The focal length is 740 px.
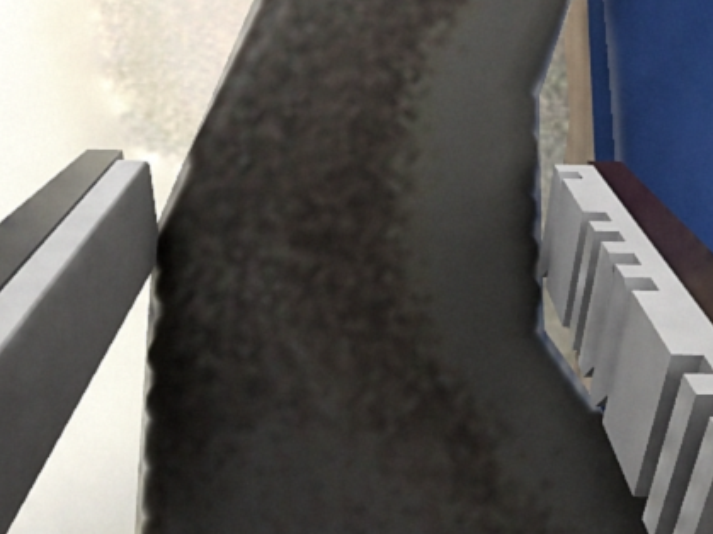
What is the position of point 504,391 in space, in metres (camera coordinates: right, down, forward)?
(0.015, 0.013, 0.074)

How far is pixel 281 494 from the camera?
7.2 cm

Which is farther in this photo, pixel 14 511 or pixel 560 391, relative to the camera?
pixel 560 391

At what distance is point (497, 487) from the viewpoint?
0.238 ft

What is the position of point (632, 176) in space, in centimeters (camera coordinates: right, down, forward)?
(2.7, -0.9, 7.3)

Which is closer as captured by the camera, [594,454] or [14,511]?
[14,511]

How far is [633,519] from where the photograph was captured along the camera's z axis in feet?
0.235

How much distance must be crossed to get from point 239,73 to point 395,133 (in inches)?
0.72

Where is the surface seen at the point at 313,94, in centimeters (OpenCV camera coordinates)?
(-0.5, -1.9, 8.1)

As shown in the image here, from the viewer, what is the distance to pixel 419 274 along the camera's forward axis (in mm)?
77

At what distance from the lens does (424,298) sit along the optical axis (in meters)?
0.076

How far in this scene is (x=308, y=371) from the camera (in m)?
0.075

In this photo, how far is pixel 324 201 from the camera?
7.9 cm

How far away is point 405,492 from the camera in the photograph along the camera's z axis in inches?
2.85

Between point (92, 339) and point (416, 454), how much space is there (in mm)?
33

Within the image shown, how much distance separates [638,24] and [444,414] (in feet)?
0.307

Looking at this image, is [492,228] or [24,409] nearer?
[24,409]

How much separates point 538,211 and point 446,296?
1.4 centimetres

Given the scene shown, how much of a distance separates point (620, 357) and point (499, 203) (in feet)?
0.093

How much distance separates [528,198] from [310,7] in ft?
0.105

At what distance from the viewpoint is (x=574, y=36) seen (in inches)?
6.31
